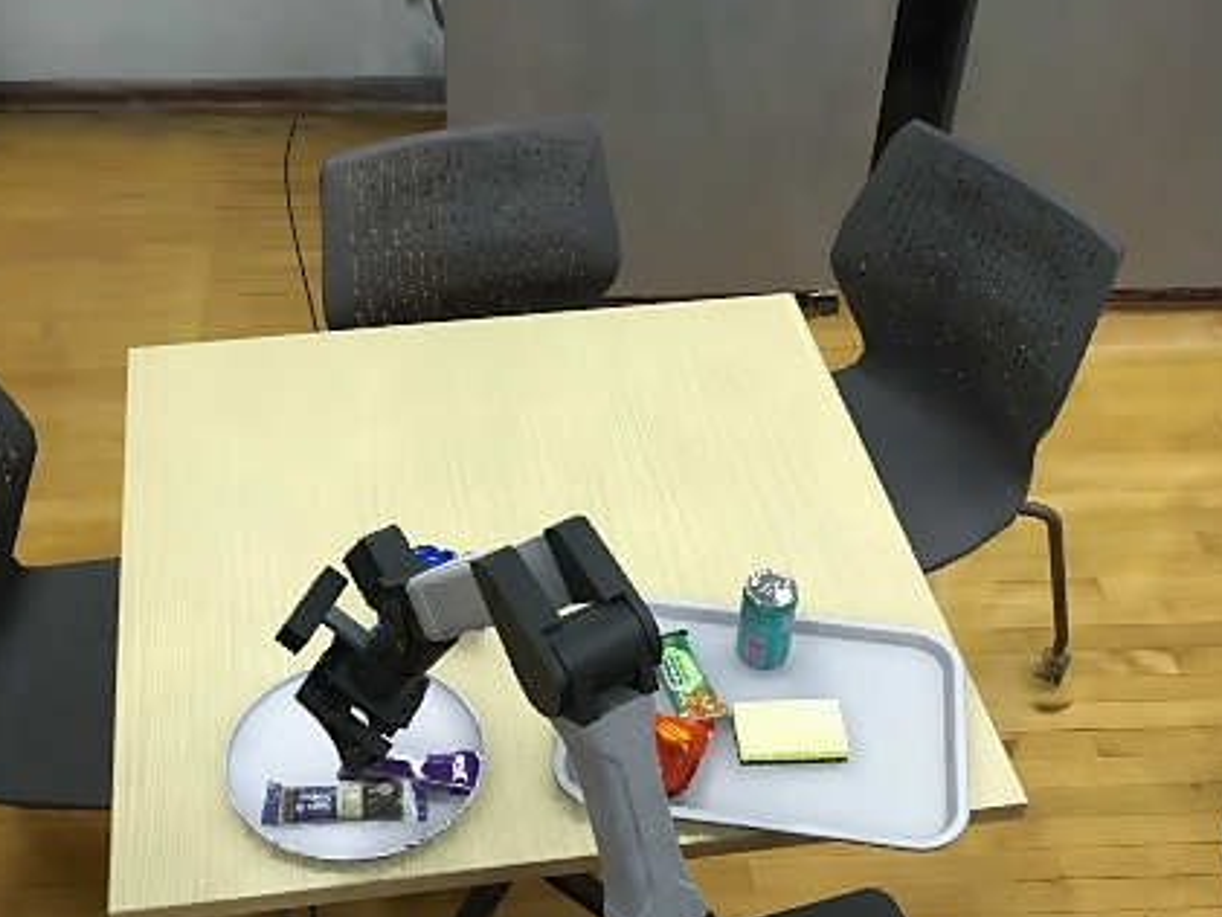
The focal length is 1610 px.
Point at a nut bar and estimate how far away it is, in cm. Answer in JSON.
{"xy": [285, 811], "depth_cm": 159.1}
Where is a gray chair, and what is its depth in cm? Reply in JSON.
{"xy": [962, 465], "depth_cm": 245.4}
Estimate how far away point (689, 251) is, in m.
3.254
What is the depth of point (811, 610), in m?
1.813
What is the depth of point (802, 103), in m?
3.041
